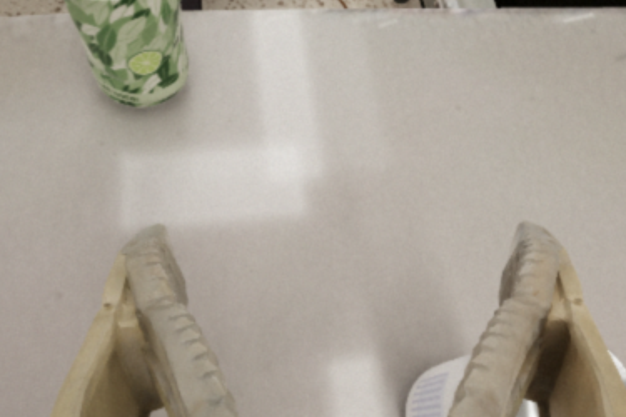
Say whether the spot at x=39, y=332 is left of the gripper. Return a boolean.
Answer: true
Which side would I find the spot at x=207, y=132 on relative to my fingers, left or right?
Answer: My answer: left.
Sideways, where's the spot at x=294, y=184 compared to the fingertips in centimeters?
Answer: 3.2 centimeters to the left or so.
Advance the TCP 8 centimeters along its approach direction: would it remain short of the spot at x=39, y=332? Return a boolean.
Answer: false
Determine the axial distance between the fingertips and the spot at x=207, y=132. Measure in centimeters.
Answer: Something like 17.8 centimeters.
How far ahead of the fingertips is the spot at x=294, y=184, measured along the gripper's pointing direction in centimeters?
Answer: Something like 15.4 centimeters.
